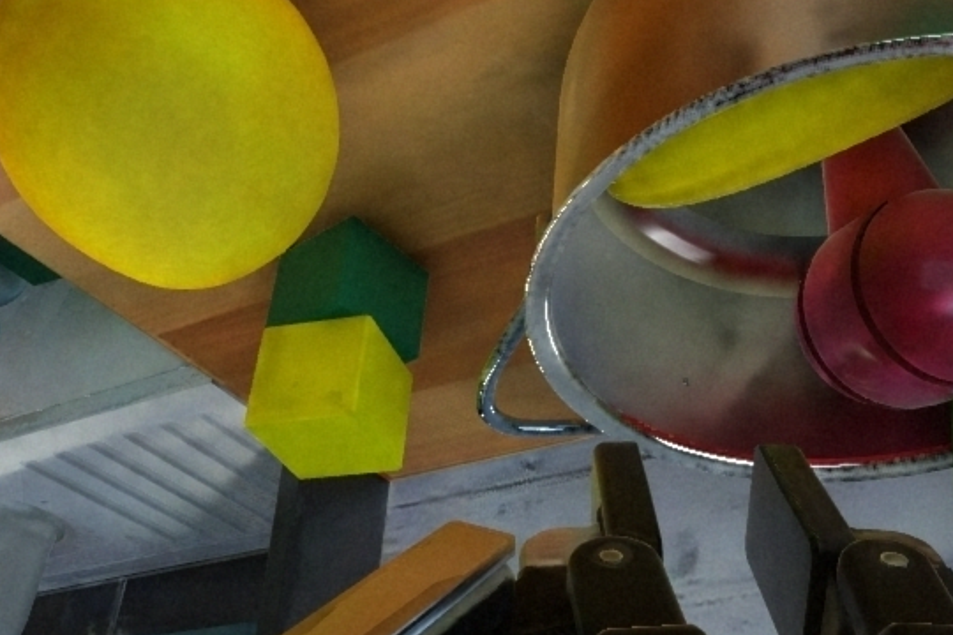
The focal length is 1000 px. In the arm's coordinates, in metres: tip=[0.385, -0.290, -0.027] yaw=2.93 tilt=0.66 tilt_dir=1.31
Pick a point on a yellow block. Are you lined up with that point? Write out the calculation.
Yellow block: at (327, 392)
Where the gripper would land if lowered vertically: (684, 187)
Error right in the image ≈ -0.078 m
Error up in the image ≈ -0.055 m
Image right, in the arm's axes = (cos(yaw), sin(yaw)) = (cos(2.93), sin(2.93)) = (-0.978, 0.210)
Image up, in the arm's axes = (-sin(yaw), cos(yaw)) = (-0.210, -0.978)
Move = error right × image right + error up × image up = -0.078 × (-0.978, 0.210) + (-0.055) × (-0.210, -0.978) = (0.088, 0.037) m
New position = tip + move = (0.385, -0.290) + (0.088, 0.037) = (0.473, -0.253) m
Length of the move = √(0.088² + 0.037²) = 0.095 m
Lined up (within 0.02 m)? 0.095 ≥ 0.02, so no
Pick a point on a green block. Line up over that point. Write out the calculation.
Green block: at (334, 288)
Where the gripper would land if lowered vertically: (684, 187)
Error right in the image ≈ -0.080 m
Error up in the image ≈ -0.051 m
Image right, in the arm's axes = (cos(yaw), sin(yaw)) = (cos(2.93), sin(2.93)) = (-0.978, 0.210)
Image up, in the arm's axes = (-sin(yaw), cos(yaw)) = (-0.210, -0.978)
Move = error right × image right + error up × image up = -0.080 × (-0.978, 0.210) + (-0.051) × (-0.210, -0.978) = (0.089, 0.033) m
New position = tip + move = (0.385, -0.290) + (0.089, 0.033) = (0.474, -0.257) m
Length of the move = √(0.089² + 0.033²) = 0.095 m
Lined up before moving (within 0.02 m)? 0.095 ≥ 0.02, so no
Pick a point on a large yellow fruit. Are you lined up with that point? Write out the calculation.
Large yellow fruit: at (177, 97)
Where the gripper would land if lowered vertically: (684, 187)
Error right in the image ≈ -0.091 m
Error up in the image ≈ 0.028 m
Image right, in the arm's axes = (cos(yaw), sin(yaw)) = (cos(2.93), sin(2.93)) = (-0.978, 0.210)
Image up, in the arm's axes = (-sin(yaw), cos(yaw)) = (-0.210, -0.978)
Move = error right × image right + error up × image up = -0.091 × (-0.978, 0.210) + 0.028 × (-0.210, -0.978) = (0.083, -0.046) m
New position = tip + move = (0.385, -0.290) + (0.083, -0.046) = (0.468, -0.336) m
Length of the move = √(0.083² + (-0.046)²) = 0.095 m
Lined up (within 0.02 m)? 0.095 ≥ 0.02, so no
